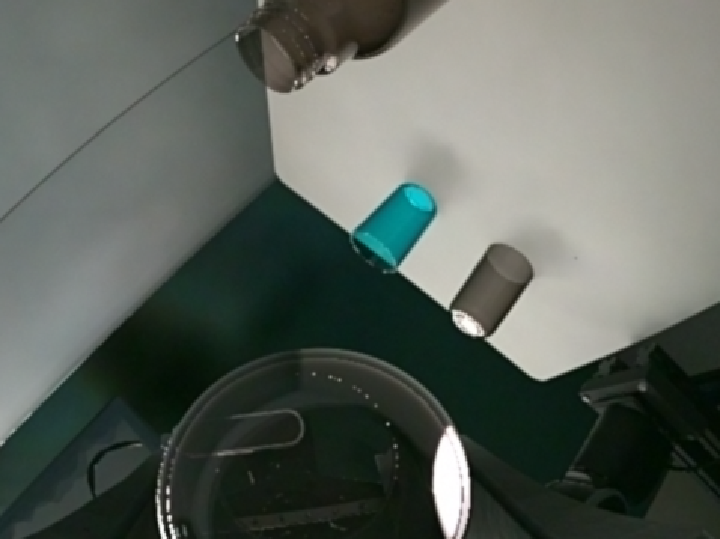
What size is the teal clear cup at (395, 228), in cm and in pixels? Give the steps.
Real span ~ 11.8 cm
Edge pixels: (364, 260), (430, 194)
Span in the image = sqrt((430 - 364)**2 + (260 - 194)**2) = 93 px
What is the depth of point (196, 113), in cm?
77.9
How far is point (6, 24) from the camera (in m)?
0.44
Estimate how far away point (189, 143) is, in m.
0.81
